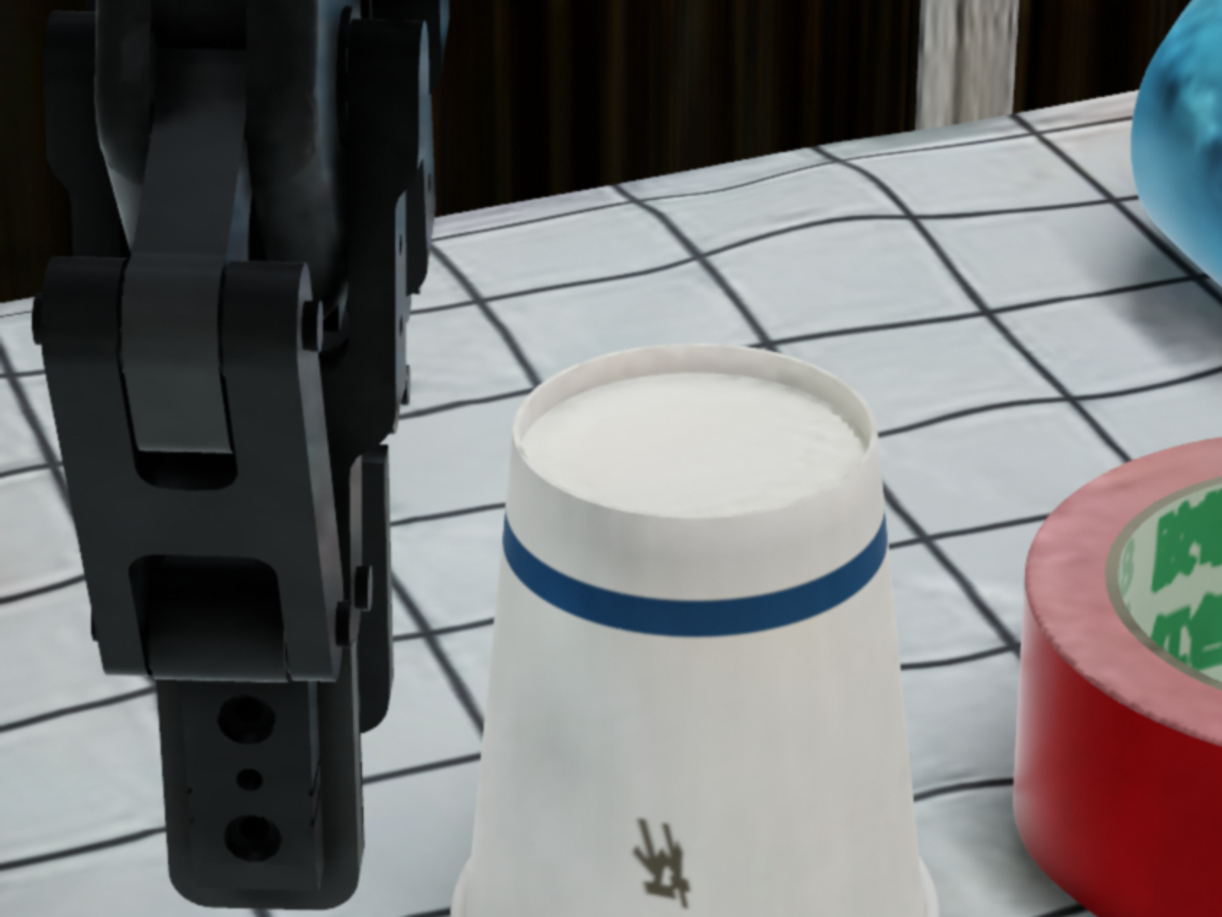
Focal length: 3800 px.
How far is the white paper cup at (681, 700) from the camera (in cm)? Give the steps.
Actual size ≈ 6.0 cm
Edge pixels: (489, 676), (906, 730)
Size in the image = √((906 − 489)² + (730 − 676)²) = 420 px
Distance from the camera = focal length × actual size ÷ size in the image = 3800 × 6.0 ÷ 420 = 54.3 cm
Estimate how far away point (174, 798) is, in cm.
43.3
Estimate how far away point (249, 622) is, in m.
0.393
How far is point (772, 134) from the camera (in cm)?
134.4
